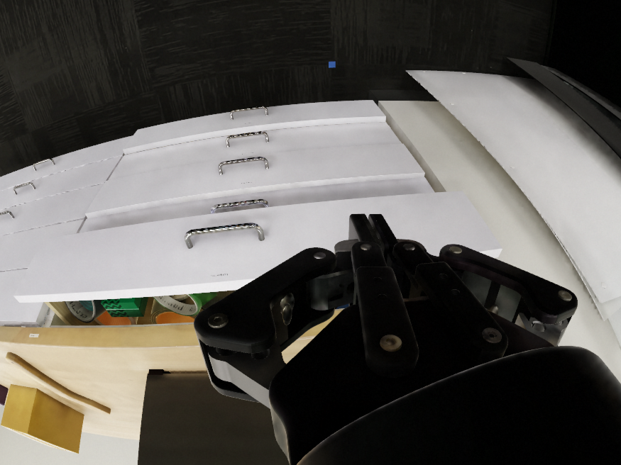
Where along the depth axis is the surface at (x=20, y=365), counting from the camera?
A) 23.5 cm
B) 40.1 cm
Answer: B)
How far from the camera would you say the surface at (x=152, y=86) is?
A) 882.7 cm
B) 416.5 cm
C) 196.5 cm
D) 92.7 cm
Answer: D)
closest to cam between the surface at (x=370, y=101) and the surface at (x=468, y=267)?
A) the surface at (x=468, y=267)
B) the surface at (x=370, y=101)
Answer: A)
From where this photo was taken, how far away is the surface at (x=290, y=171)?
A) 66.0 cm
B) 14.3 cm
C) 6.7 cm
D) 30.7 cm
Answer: A)
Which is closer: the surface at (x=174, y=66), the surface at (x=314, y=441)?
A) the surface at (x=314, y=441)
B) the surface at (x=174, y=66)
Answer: A)
